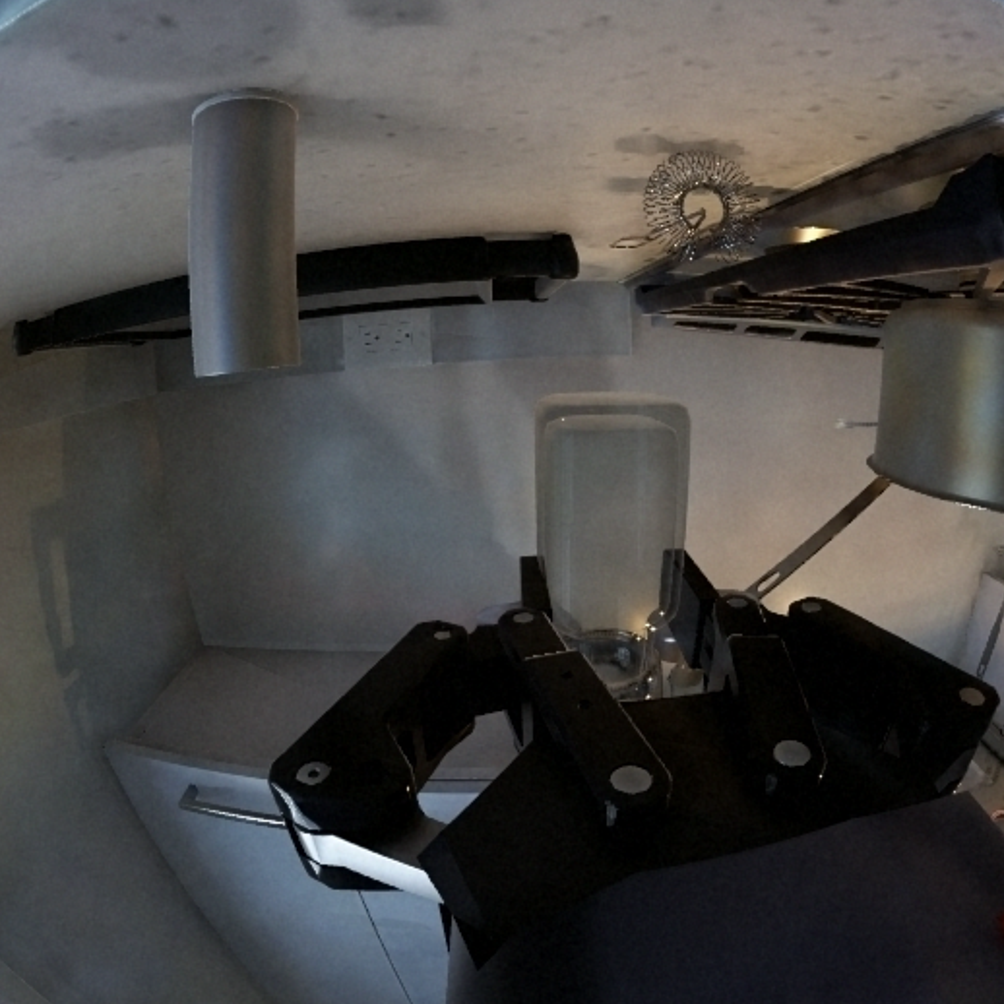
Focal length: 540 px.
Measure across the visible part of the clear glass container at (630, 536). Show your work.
Actual size ≈ 4.0 cm
Edges: (536, 536), (686, 536)
Size in the image = 686 − 536 = 150 px
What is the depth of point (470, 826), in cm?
6.6
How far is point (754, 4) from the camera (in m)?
0.076
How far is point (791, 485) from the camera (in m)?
0.745
